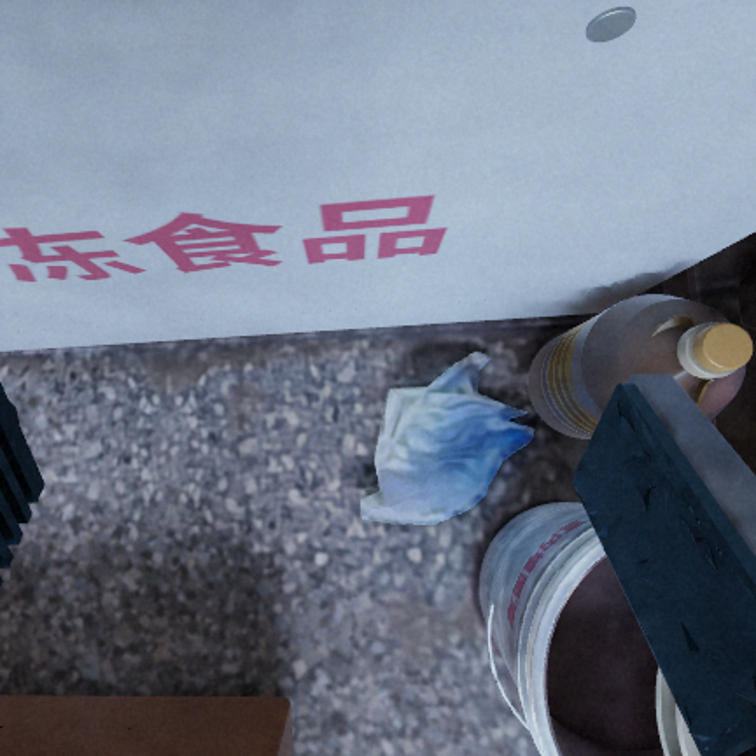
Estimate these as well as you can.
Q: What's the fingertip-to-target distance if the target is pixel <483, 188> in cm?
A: 36.0
